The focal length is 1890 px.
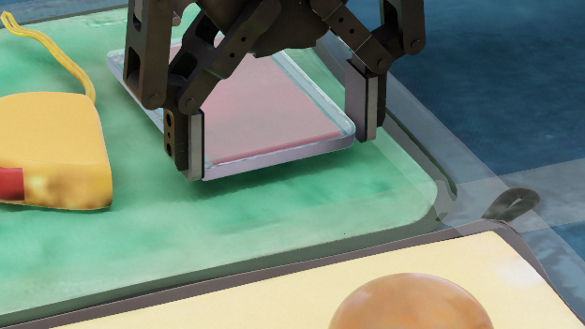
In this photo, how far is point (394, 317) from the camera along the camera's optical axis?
0.728 meters

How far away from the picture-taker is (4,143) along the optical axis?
89.8 centimetres

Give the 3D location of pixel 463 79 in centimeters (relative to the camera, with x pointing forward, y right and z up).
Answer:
(102.6, 9.3, 4.6)

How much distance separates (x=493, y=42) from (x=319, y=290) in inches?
10.76

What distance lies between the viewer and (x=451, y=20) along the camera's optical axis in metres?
1.089

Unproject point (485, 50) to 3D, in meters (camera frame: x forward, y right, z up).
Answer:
(1.056, 0.107, 0.064)

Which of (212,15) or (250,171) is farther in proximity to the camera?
(250,171)

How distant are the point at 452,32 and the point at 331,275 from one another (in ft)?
0.869

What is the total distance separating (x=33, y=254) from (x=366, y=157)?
18.0 centimetres

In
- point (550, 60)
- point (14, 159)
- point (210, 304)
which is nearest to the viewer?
point (210, 304)

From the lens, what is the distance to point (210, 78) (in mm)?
870

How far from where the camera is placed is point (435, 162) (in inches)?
37.01

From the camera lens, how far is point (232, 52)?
0.862 meters

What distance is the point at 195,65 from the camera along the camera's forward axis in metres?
0.887

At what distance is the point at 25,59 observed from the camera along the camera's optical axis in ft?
3.393

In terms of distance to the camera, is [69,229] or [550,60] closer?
[69,229]

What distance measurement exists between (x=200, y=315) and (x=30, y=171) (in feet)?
0.398
